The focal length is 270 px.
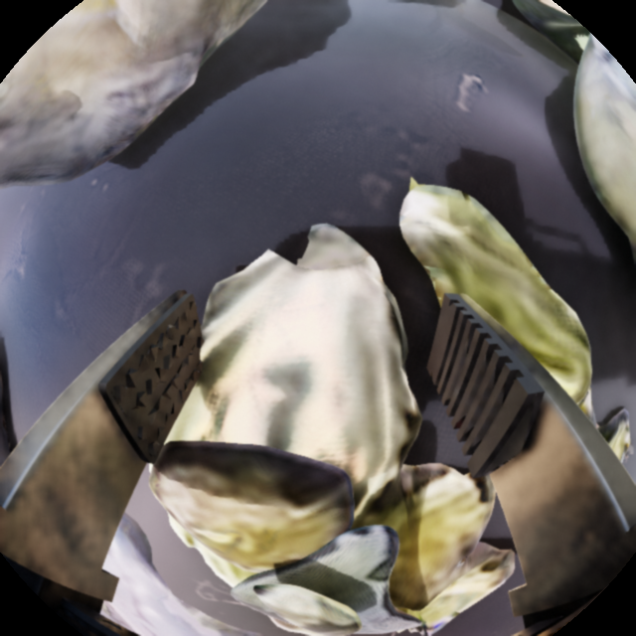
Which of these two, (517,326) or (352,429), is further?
(517,326)

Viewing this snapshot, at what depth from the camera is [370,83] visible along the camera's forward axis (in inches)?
3.59

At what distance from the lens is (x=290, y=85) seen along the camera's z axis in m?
0.09

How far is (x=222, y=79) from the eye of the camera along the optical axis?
0.308 feet

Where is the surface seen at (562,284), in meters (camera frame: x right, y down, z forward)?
(0.105, -0.014, 0.082)

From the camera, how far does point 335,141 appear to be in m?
0.09

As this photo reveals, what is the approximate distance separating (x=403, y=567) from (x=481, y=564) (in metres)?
0.04

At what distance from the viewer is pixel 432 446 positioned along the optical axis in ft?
0.26

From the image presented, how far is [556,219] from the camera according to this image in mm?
84

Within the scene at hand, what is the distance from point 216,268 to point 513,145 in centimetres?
14.3

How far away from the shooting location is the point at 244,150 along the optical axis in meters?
0.09

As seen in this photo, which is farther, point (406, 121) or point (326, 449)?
point (406, 121)

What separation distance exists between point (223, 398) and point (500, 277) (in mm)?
98

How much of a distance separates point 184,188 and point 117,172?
0.05 meters

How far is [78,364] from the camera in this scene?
85 mm

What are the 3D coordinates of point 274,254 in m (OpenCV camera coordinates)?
(-0.014, -0.020, 0.085)
